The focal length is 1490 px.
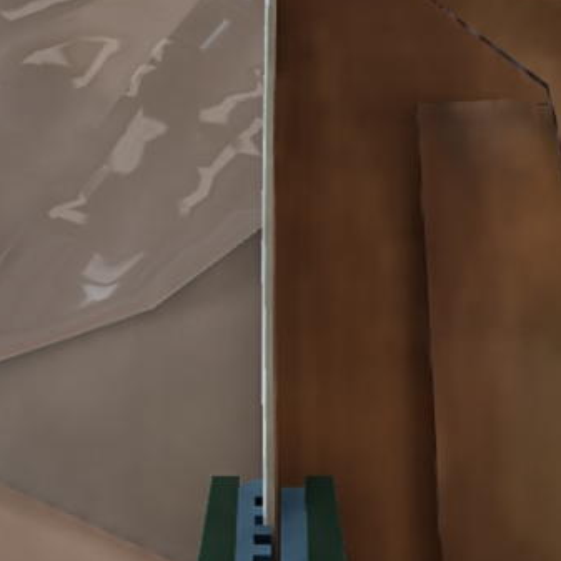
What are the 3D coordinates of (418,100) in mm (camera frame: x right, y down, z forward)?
(23, -29, 243)

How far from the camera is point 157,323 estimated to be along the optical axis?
268 millimetres

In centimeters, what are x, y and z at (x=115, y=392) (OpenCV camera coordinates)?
(-2.9, 2.0, 26.3)

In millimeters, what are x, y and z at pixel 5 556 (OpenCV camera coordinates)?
(-46, 46, 249)

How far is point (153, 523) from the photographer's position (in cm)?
25.2

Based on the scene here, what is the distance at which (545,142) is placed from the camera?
0.240m

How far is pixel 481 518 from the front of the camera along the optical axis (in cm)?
21.0

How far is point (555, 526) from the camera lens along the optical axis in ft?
0.690

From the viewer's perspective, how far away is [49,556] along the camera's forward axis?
249 millimetres

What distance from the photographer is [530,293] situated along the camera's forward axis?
8.92 inches

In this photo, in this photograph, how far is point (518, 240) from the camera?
231 mm

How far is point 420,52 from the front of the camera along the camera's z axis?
0.247m
